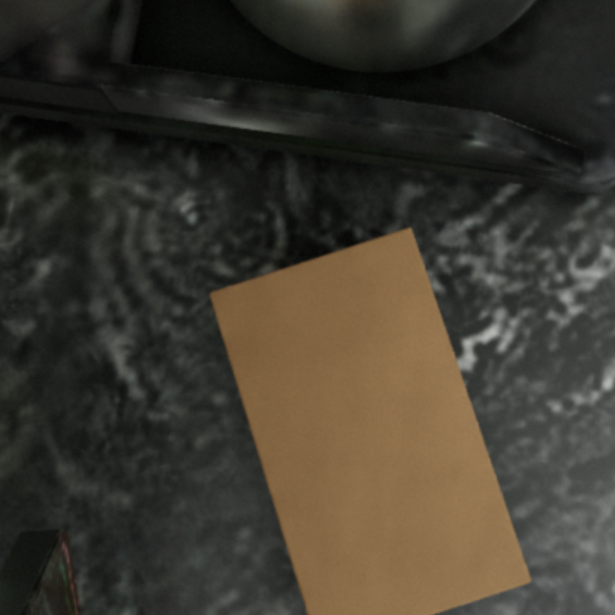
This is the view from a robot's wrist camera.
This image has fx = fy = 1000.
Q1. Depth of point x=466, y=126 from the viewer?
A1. 40 cm.

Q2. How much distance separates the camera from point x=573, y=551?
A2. 41 cm.

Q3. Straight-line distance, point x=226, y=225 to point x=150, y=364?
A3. 7 cm.

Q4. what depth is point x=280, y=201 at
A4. 44 cm.

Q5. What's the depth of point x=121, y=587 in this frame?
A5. 43 cm.

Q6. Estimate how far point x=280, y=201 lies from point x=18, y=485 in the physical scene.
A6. 17 cm.

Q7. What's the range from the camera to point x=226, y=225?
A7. 45 cm.

